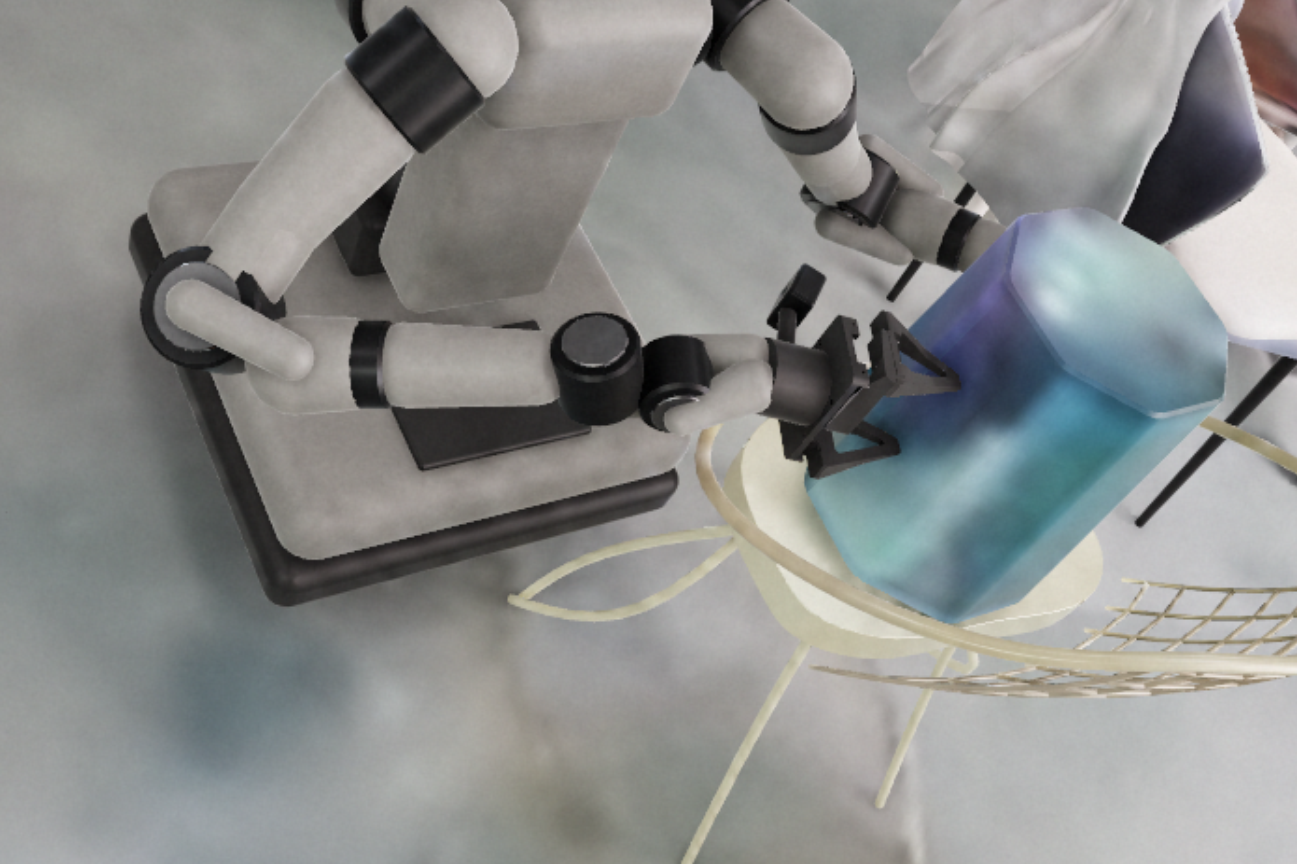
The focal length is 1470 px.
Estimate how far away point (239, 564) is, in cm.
153.9
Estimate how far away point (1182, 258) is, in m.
1.61
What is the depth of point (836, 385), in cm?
104.7
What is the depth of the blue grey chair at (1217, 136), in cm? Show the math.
Actual size ≈ 9.8 cm
Edge pixels: (1172, 117), (1268, 158)
Size in pixels = √((1268 − 1172)² + (158 − 117)²) = 104 px
Distance from the camera = focal length × actual size ÷ size in pixels = 1470 × 9.8 ÷ 104 = 138.5 cm
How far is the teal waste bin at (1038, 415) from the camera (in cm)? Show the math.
Actual size ≈ 35.2 cm
Edge pixels: (854, 575), (1173, 256)
Size in pixels = √((1173 − 854)² + (575 − 256)²) = 451 px
Distance from the camera = focal length × actual size ÷ size in pixels = 1470 × 35.2 ÷ 451 = 114.7 cm
